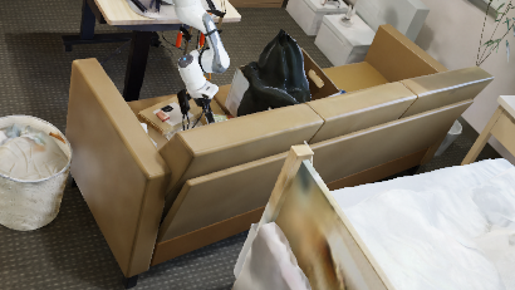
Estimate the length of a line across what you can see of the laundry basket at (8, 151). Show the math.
Real span ~ 49.4 cm
Edge pixels: (16, 115), (38, 228)
Span in pixels = sqrt((38 - 16)**2 + (228 - 115)**2) = 115 px
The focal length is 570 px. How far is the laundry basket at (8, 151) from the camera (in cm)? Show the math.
Depth = focal length * real span / span in pixels = 570 * 49.4 / 115 = 244.9 cm
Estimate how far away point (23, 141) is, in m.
2.361
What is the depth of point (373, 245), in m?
1.873
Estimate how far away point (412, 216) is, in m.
2.037
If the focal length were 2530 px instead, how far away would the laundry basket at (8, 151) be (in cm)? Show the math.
Depth = focal length * real span / span in pixels = 2530 * 49.4 / 115 = 1086.8 cm
